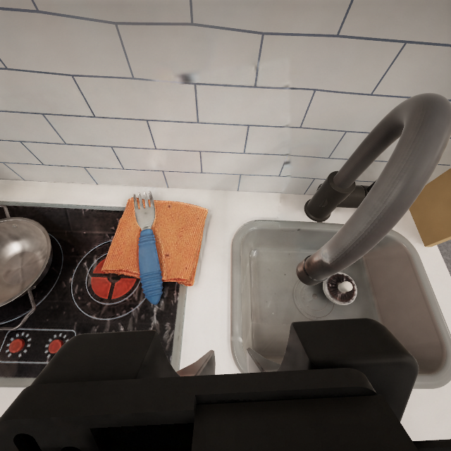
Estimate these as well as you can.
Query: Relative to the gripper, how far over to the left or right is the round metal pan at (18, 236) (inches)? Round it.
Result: Roughly 10 in left.
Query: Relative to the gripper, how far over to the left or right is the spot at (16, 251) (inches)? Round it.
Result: Roughly 10 in left.
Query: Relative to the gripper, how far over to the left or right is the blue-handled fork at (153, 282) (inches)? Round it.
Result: Roughly 3 in left.
